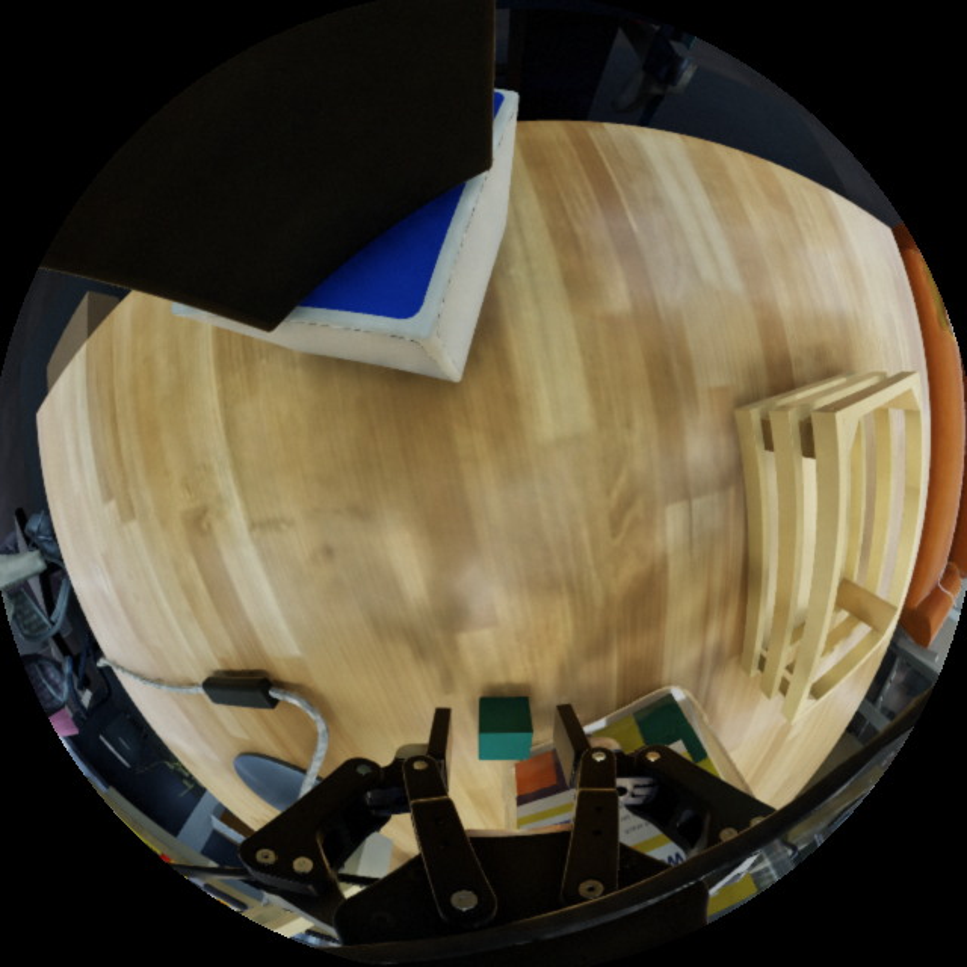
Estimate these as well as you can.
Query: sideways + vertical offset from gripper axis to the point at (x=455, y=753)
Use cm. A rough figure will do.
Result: It's 3 centimetres to the left and 5 centimetres down.
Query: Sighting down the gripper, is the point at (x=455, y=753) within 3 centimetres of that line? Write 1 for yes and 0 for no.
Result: 0
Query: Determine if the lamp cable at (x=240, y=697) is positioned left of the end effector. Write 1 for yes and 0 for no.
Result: 1
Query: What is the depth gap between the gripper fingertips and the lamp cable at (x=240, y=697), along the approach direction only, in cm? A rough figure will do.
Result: 1 centimetre.
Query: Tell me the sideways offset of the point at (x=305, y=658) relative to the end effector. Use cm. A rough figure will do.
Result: 10 centimetres to the left.
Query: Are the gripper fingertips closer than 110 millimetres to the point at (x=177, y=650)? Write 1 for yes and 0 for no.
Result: 0
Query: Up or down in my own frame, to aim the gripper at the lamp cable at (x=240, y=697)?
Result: Move the gripper down.
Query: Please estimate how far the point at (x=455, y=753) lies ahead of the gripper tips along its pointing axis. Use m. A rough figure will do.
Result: 0.04 metres.
